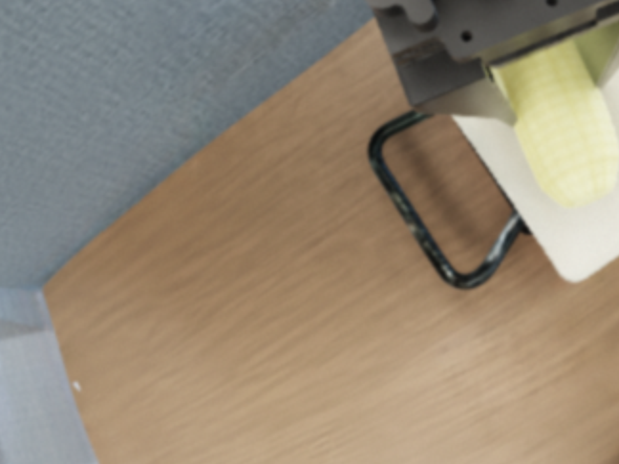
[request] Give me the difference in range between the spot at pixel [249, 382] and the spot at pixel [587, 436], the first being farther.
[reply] ~94 mm.
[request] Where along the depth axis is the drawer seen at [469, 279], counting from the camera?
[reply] ~265 mm.
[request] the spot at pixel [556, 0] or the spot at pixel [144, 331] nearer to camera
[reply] The spot at pixel [556, 0].
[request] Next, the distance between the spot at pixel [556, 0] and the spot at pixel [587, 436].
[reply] ~255 mm.
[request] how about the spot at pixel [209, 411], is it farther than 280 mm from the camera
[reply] Yes.
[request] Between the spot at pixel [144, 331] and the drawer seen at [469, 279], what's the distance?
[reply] ~253 mm.
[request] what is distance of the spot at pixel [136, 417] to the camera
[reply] ~399 mm.
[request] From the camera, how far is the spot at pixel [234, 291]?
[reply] ~374 mm.
